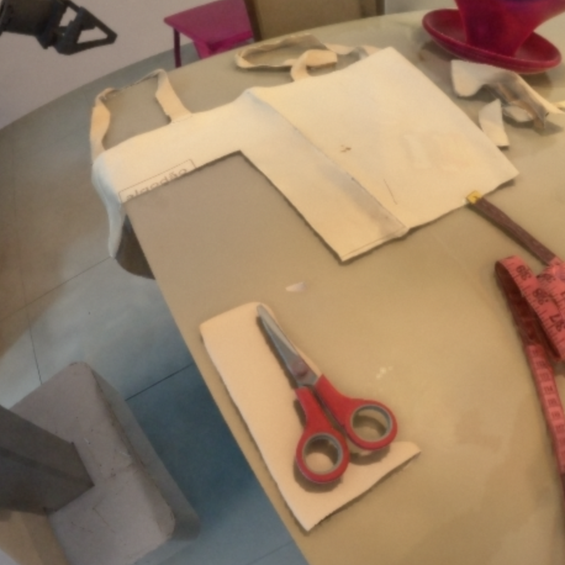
the large flat cream fabric @ <299, 127> range from camera (centimeters) = 42.8
the red scissors @ <323, 429> range from camera (centimeters) = 23.2
the magenta round container @ <505, 27> range from camera (centimeters) = 48.5
the spot at pixel <246, 404> range from camera (centimeters) = 25.7
the crumpled cream fabric offcut @ <529, 101> range from camera (centimeters) = 42.1
the spot at pixel <159, 485> range from camera (centimeters) = 75.0
the spot at pixel <501, 284> distance from lens (centimeters) = 29.6
